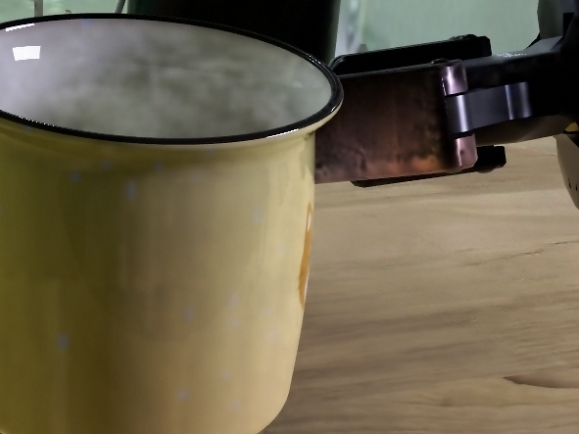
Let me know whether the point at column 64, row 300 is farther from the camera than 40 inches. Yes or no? no
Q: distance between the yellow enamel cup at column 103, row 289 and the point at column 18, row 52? about 3.3 inches
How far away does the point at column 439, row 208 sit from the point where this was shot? about 32.5 inches
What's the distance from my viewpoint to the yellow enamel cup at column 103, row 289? about 19.4 inches
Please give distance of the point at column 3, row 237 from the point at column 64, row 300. about 0.8 inches
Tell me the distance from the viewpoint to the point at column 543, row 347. about 27.8 inches
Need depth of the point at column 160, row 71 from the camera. about 22.2 inches
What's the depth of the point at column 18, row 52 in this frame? about 21.5 inches
